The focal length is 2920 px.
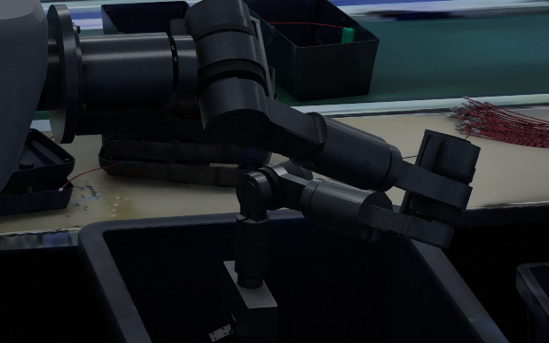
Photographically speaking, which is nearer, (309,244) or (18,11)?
(18,11)

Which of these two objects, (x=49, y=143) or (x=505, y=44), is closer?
(x=49, y=143)

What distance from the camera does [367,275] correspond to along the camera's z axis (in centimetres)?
437.2

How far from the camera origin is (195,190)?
4.493 m

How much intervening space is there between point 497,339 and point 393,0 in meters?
1.616

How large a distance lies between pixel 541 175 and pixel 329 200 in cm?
68.4

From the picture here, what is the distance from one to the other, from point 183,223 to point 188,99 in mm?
620

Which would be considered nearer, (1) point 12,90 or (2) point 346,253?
(1) point 12,90

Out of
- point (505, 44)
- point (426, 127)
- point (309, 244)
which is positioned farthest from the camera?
point (505, 44)

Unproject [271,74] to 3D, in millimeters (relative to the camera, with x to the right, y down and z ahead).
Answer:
(-4, -152, 4592)

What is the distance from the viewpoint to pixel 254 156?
4485mm

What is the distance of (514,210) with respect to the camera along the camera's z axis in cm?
447.8

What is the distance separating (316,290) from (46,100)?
2.806 ft

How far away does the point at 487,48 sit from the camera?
5204mm

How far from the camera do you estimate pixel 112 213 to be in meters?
4.397

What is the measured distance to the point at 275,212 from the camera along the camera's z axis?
433.5 centimetres

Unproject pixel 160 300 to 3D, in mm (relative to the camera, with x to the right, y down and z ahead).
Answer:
(-168, 191, 4307)

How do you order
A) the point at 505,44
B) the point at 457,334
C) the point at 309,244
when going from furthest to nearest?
1. the point at 505,44
2. the point at 309,244
3. the point at 457,334

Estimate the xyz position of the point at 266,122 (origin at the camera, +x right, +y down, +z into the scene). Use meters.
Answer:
(-0.010, -0.061, 3.666)

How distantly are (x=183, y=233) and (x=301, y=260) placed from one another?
18.9cm

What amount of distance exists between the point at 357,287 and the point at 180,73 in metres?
0.817

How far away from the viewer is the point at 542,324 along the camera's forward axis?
428.4 cm

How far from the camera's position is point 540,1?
541.9cm
